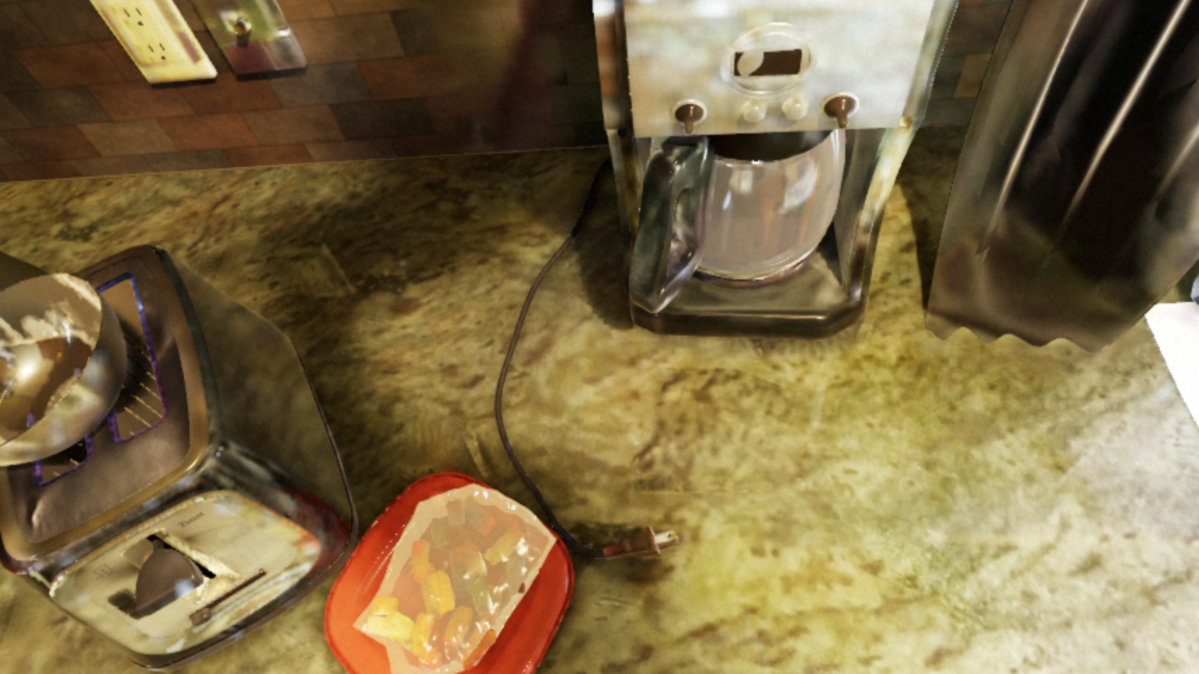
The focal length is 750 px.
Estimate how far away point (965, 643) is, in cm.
47.0
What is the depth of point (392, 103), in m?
0.762
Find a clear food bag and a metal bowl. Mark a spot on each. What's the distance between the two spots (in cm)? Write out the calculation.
Clear food bag: at (462, 570), depth ≈ 52.3 cm
Metal bowl: at (10, 334), depth ≈ 47.9 cm
Offset in the image plane ≈ 33.3 cm
Depth offset = 52.3 - 47.9 = 4.4 cm
Distance = sqrt(offset in the image plane^2 + depth offset^2) = sqrt(33.3^2 + 4.4^2) = 33.6 cm
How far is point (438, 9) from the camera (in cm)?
66.7
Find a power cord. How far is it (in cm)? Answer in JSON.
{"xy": [650, 539], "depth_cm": 51.7}
